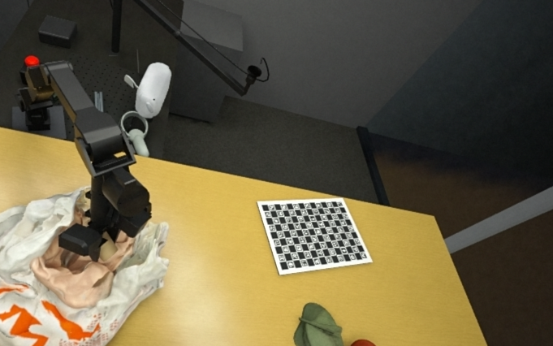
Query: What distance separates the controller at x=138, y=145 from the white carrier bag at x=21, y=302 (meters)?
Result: Approx. 0.58 m
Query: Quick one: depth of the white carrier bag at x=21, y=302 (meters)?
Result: Approx. 0.51 m
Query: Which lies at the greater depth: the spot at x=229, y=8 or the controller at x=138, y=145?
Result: The spot at x=229, y=8
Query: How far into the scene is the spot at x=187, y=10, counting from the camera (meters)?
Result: Approx. 1.93 m
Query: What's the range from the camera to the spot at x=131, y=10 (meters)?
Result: Approx. 1.40 m
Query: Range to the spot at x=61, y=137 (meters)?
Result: Approx. 0.89 m
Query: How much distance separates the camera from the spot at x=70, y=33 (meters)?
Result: Approx. 1.11 m
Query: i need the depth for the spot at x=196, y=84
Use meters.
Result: Approx. 2.08 m
